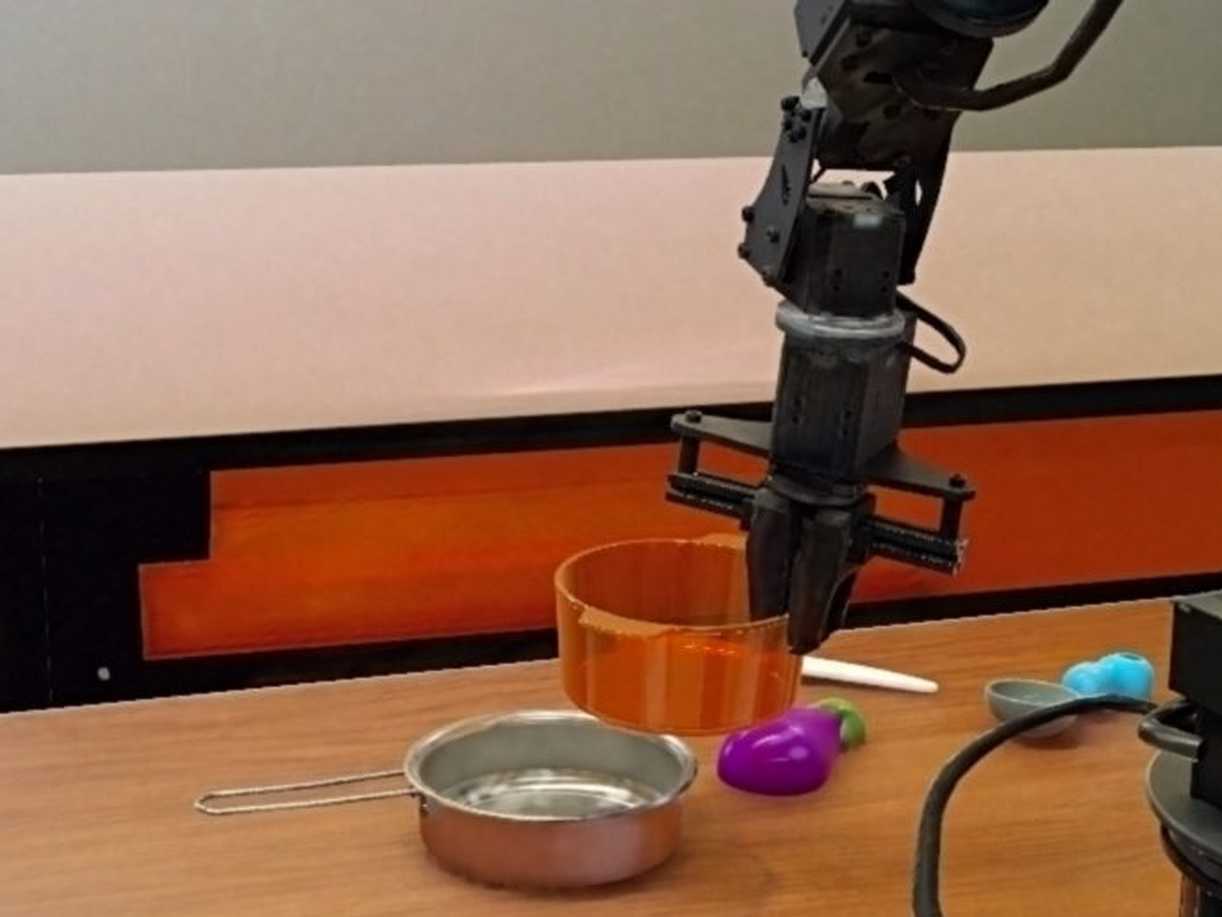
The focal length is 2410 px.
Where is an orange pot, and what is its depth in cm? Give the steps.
Position in the image: (628, 603)
Endpoints: (558, 648), (786, 628)
Size in the image = sqrt((786 - 558)^2 + (648 - 628)^2) = 229 px
Actual size ≈ 7.5 cm
Depth = focal length * actual size / size in the image = 2410 * 7.5 / 229 = 78.9 cm
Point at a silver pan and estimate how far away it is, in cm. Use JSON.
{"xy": [482, 778], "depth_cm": 85.5}
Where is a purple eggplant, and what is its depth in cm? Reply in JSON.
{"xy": [775, 750], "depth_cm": 86.2}
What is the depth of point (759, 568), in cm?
76.2
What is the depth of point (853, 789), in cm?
87.0
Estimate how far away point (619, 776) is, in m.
0.857
